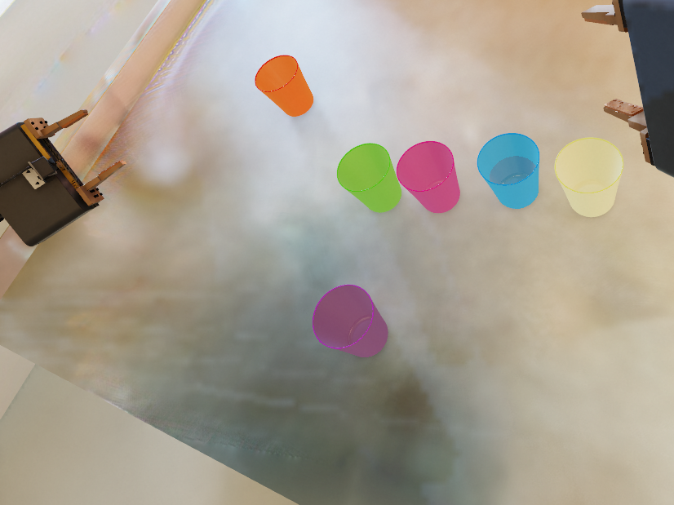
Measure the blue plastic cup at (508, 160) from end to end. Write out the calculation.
True span ≈ 9.9 cm
Edges: (508, 133), (508, 207)
Apparent span = 207 − 133 = 74 px
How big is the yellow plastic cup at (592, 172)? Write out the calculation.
True span ≈ 9.8 cm
Edges: (576, 139), (610, 209)
Apparent span = √((610 − 576)² + (209 − 139)²) = 78 px
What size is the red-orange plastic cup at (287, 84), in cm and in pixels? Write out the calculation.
True span ≈ 10.4 cm
Edges: (265, 62), (310, 107)
Apparent span = √((310 − 265)² + (107 − 62)²) = 64 px
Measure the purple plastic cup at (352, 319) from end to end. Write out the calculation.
True span ≈ 9.7 cm
Edges: (314, 308), (387, 330)
Apparent span = √((387 − 314)² + (330 − 308)²) = 76 px
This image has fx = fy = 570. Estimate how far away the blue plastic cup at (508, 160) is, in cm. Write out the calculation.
Distance = focal length × true span ÷ apparent span = 570 × 9.9 ÷ 74 = 76.3 cm
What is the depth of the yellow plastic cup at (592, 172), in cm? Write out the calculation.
Distance = focal length × true span ÷ apparent span = 570 × 9.8 ÷ 78 = 71.6 cm
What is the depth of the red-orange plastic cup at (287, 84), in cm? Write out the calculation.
Distance = focal length × true span ÷ apparent span = 570 × 10.4 ÷ 64 = 92.6 cm
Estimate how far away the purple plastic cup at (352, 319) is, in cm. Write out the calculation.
Distance = focal length × true span ÷ apparent span = 570 × 9.7 ÷ 76 = 72.8 cm
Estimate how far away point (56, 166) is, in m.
0.725
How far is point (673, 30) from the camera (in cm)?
32.8
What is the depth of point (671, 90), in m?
0.357
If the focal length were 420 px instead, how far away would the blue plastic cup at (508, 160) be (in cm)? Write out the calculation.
Distance = focal length × true span ÷ apparent span = 420 × 9.9 ÷ 74 = 56.2 cm
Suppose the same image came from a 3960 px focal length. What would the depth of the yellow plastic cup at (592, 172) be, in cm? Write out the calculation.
Distance = focal length × true span ÷ apparent span = 3960 × 9.8 ÷ 78 = 497.5 cm
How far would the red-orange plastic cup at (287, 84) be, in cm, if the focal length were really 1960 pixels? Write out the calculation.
Distance = focal length × true span ÷ apparent span = 1960 × 10.4 ÷ 64 = 318.5 cm
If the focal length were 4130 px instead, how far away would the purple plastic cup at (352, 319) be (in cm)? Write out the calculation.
Distance = focal length × true span ÷ apparent span = 4130 × 9.7 ÷ 76 = 527.1 cm
